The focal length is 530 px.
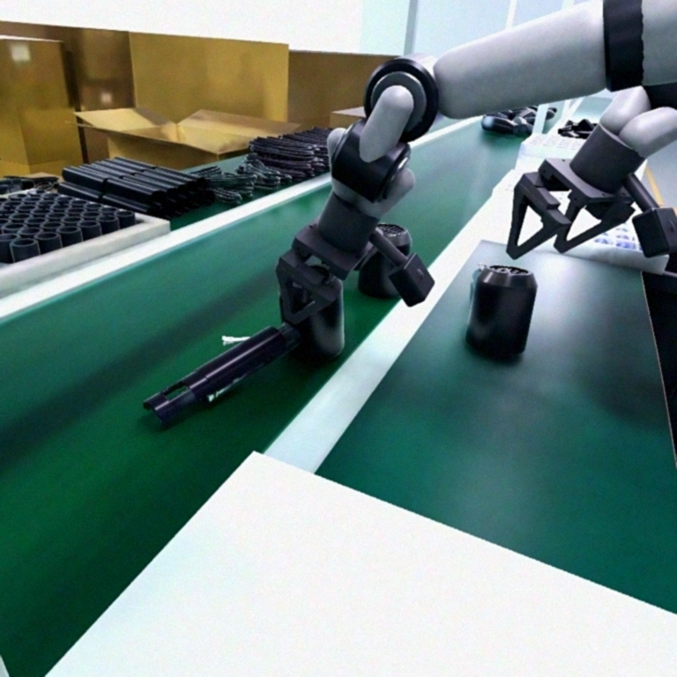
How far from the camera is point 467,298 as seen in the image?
0.820m

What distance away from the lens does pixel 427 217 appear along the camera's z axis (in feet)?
4.009

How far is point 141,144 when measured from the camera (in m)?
1.904

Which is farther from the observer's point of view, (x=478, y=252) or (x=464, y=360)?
(x=478, y=252)

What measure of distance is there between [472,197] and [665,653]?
1345 millimetres

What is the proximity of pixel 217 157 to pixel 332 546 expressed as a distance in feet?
5.740

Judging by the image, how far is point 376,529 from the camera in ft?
0.766

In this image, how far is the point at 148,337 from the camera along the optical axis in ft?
2.145

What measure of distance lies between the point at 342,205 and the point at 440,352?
0.821ft

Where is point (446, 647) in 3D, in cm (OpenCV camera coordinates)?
(3.9, 11.1, 18.9)

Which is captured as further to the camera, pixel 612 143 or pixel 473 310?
pixel 473 310

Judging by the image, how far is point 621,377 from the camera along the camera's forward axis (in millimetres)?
644

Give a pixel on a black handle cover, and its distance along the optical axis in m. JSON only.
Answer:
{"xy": [257, 343], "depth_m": 0.566}

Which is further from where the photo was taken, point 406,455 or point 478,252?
point 478,252

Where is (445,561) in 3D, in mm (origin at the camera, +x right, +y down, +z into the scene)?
(45, 93, 221)

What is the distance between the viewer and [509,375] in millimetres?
630

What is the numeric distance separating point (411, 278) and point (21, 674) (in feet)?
1.382

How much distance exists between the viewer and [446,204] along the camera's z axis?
1334 mm
